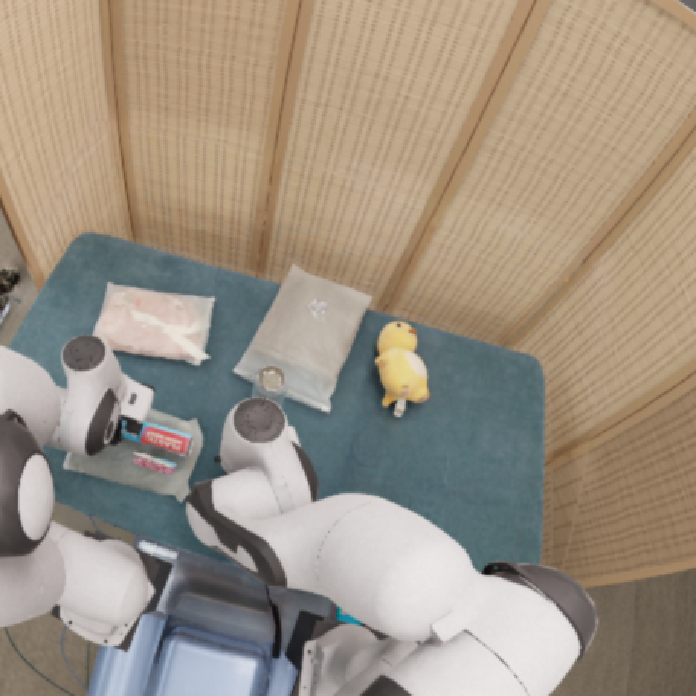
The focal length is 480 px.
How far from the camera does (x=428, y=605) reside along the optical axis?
1.039 ft

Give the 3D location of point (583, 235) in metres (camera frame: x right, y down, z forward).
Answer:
(0.698, -0.316, 1.281)

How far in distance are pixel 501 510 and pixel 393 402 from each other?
0.380m

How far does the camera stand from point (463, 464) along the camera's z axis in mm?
1127

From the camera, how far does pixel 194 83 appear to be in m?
1.085

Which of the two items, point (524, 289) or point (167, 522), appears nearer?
point (167, 522)

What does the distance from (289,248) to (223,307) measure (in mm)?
503

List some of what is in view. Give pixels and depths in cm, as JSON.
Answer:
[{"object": "grey frosted zip bag", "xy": [321, 321], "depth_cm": 120.0}, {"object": "yellow plush toy", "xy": [409, 380], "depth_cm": 108.1}]

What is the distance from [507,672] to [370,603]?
11.6cm

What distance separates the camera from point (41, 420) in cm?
41.5

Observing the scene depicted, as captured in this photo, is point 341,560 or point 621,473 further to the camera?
point 621,473

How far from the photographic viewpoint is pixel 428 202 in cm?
131.7

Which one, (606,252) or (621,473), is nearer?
(621,473)

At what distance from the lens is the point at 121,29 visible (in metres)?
0.936

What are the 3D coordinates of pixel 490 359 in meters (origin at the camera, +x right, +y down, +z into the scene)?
(0.393, 0.035, 1.293)

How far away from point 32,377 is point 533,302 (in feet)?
4.970

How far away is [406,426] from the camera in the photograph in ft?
3.748

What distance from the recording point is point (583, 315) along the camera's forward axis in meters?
1.369
